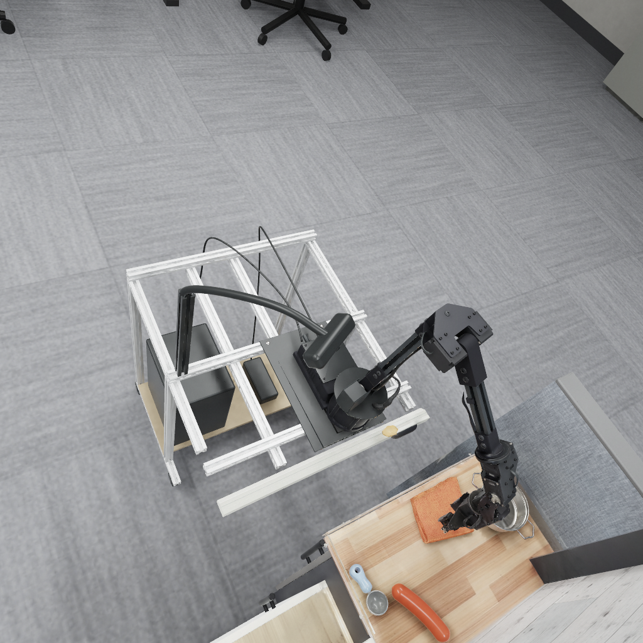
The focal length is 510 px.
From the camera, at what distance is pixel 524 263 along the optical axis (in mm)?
2358

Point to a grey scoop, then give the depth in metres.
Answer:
(380, 605), 0.833 metres

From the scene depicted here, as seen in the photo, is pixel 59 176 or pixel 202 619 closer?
pixel 202 619

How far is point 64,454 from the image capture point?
140.1 centimetres

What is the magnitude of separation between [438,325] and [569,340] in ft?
5.690

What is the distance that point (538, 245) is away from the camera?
2.461 meters

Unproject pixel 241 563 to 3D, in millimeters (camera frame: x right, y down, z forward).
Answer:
(-216, 654, 1366)

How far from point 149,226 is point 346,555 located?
1.465m

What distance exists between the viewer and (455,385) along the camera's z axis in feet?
6.143

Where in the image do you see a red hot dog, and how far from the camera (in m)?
[438, 625], 0.821 m

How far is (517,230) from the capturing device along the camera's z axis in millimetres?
2480

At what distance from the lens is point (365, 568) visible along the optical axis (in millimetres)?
866

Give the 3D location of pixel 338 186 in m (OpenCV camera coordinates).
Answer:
(0.076, -0.616, 2.315)

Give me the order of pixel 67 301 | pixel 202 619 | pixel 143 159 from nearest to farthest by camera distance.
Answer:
pixel 202 619
pixel 67 301
pixel 143 159

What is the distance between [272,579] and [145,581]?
0.325 metres

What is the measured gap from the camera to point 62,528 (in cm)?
130.3

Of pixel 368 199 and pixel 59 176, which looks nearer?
pixel 59 176

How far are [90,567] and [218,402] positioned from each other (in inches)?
20.58

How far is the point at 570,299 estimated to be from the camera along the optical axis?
2302mm
